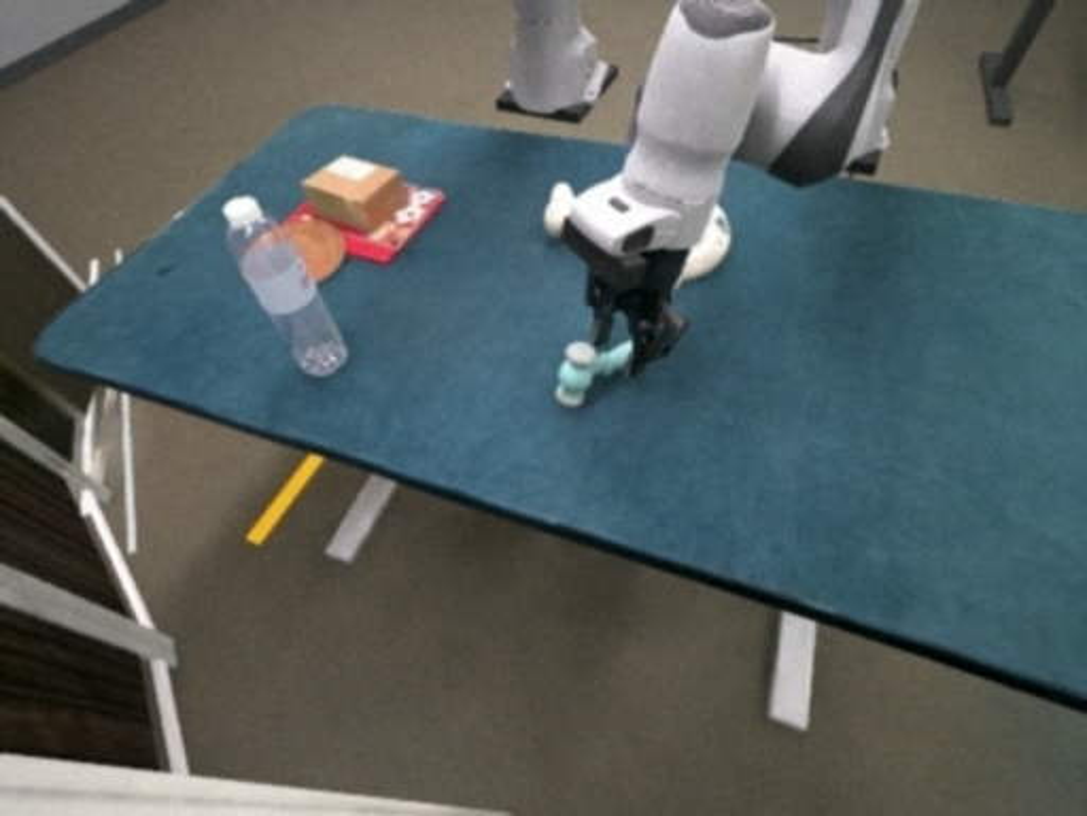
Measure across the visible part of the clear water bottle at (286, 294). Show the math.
Actual span ~ 5.7 cm
Edges: (265, 308), (311, 280)
Span in pixels = sqrt((311 - 265)**2 + (308 - 280)**2) = 54 px
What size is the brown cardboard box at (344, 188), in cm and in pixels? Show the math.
Actual span ~ 14.0 cm
Edges: (310, 177), (402, 208)
Span in pixels = sqrt((402 - 310)**2 + (208 - 177)**2) = 97 px
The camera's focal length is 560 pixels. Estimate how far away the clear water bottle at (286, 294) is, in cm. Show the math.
Depth = focal length * actual span / span in pixels = 560 * 5.7 / 54 = 59.1 cm
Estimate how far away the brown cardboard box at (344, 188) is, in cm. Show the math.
Depth = focal length * actual span / span in pixels = 560 * 14.0 / 97 = 80.8 cm
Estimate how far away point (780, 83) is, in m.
0.463
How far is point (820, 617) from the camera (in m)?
0.512
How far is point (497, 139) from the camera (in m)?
1.013
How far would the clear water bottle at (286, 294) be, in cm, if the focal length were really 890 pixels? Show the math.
Depth = focal length * actual span / span in pixels = 890 * 5.7 / 54 = 93.9 cm
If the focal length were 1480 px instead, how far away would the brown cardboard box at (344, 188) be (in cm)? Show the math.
Depth = focal length * actual span / span in pixels = 1480 * 14.0 / 97 = 213.6 cm
